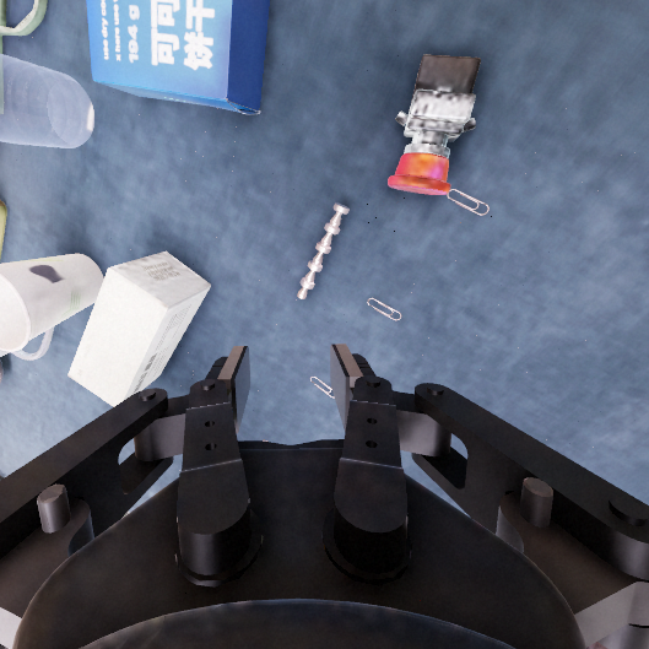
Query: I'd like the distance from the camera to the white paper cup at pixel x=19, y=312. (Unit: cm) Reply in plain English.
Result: The estimated depth of the white paper cup at pixel x=19, y=312 from the camera is 26.2 centimeters.
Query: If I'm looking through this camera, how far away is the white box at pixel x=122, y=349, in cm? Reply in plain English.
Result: Measured from the camera, the white box at pixel x=122, y=349 is 24.6 centimeters away.
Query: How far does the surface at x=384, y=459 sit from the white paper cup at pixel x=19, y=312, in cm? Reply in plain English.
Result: The white paper cup at pixel x=19, y=312 and the surface at x=384, y=459 are 35.2 centimeters apart.
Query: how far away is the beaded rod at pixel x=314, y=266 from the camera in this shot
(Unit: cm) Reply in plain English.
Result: Measured from the camera, the beaded rod at pixel x=314, y=266 is 24.5 centimeters away.
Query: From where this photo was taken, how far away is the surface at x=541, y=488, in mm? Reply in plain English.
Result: The estimated depth of the surface at x=541, y=488 from the camera is 77 millimeters.
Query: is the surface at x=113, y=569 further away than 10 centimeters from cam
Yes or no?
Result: No
